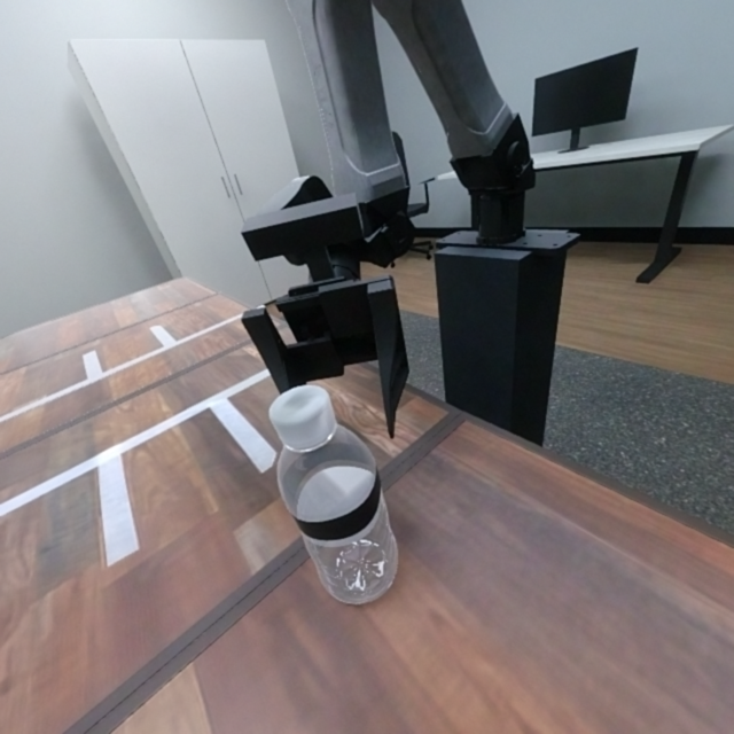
Next: the surface at (424, 514) or the clear bottle at (336, 491), which is closer to the camera?
Options: the surface at (424, 514) | the clear bottle at (336, 491)

the clear bottle at (336, 491)

Which is the far one, the surface at (172, 352) or the surface at (0, 569)?
Options: the surface at (172, 352) | the surface at (0, 569)

the surface at (172, 352)

Quick one: depth of the surface at (466, 604)?
Options: 104 millimeters | 228 millimeters

228 millimeters

